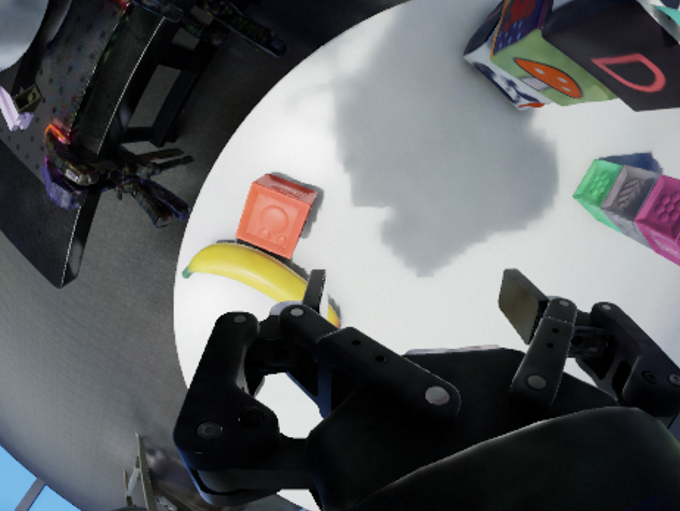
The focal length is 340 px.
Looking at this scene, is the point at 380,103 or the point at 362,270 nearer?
the point at 380,103

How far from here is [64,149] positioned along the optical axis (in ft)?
0.871

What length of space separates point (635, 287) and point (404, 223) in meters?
0.362

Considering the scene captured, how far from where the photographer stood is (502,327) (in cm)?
38.1

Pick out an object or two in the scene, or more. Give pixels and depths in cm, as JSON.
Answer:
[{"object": "red-orange cube", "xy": [270, 209], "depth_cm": 28.7}, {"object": "yellow banana", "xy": [264, 267], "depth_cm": 32.9}, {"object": "grey cube", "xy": [629, 189], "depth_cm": 23.7}]

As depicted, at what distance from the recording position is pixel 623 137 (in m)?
0.287

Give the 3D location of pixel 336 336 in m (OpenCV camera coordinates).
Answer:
(-0.001, 0.022, 0.093)

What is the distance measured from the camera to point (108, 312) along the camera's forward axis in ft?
4.315

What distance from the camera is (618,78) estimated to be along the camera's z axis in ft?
0.391

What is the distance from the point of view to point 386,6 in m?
0.844

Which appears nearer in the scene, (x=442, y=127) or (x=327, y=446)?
(x=327, y=446)

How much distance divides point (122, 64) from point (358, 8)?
2.821 feet

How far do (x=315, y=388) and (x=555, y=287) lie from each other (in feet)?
1.205

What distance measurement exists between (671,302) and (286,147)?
2.028 feet

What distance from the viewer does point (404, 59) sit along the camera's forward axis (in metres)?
0.279

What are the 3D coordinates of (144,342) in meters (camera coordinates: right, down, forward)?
(-0.881, 0.410, 1.356)

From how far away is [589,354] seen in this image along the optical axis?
0.351ft

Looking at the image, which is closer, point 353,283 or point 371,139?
point 371,139
